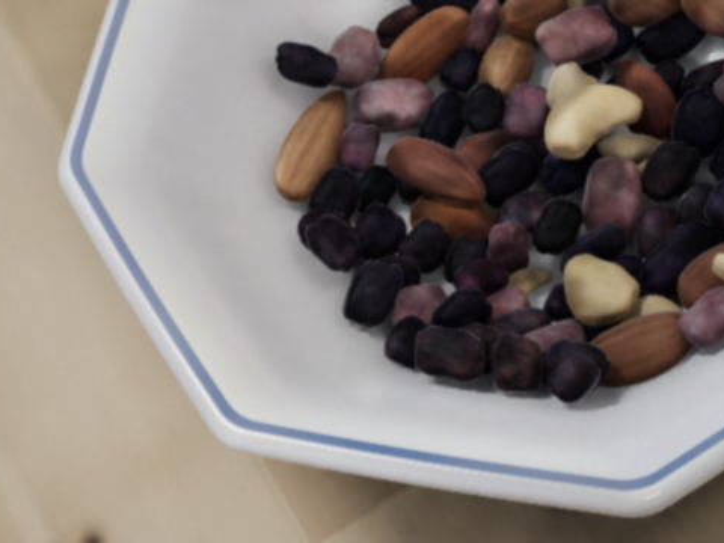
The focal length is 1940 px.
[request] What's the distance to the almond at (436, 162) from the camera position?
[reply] 36.7 cm.
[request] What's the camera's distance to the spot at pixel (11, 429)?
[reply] 38.1 cm.
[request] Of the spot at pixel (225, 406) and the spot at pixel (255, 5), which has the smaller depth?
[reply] The spot at pixel (225, 406).
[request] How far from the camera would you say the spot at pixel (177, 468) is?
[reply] 36.9 cm.
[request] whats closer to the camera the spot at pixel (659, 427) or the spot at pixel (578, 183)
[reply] The spot at pixel (659, 427).
